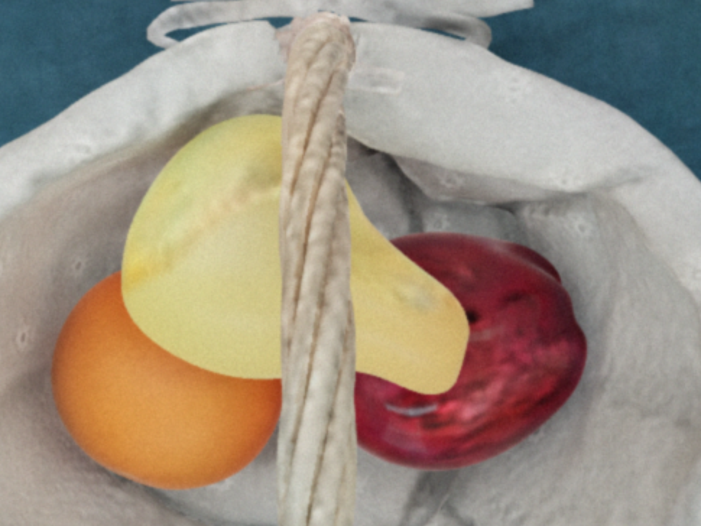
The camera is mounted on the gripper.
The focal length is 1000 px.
**Report the depth value at the spot at (2,479).
[A] 0.571m
[B] 0.294m**
[B] 0.294m

**Say the depth of the spot at (628,282).
[A] 2.221m
[B] 0.581m
[C] 0.297m
[D] 1.136m**
[C] 0.297m

**The spot at (382,32) or the spot at (323,207), farther from camera?
[A] the spot at (323,207)
[B] the spot at (382,32)**
[B] the spot at (382,32)

**is the spot at (414,294) nearer to camera compared to the spot at (204,463)
[A] Yes
[B] No**
[A] Yes

**Along the viewing direction, how far away is the spot at (648,249)?
[A] 0.188m
[B] 0.269m
[C] 0.550m
[D] 0.385m**
[B] 0.269m

**Could you work out the distance between the spot at (2,479) and the spot at (323,207)?
[A] 0.178m
[B] 0.348m**
[A] 0.178m

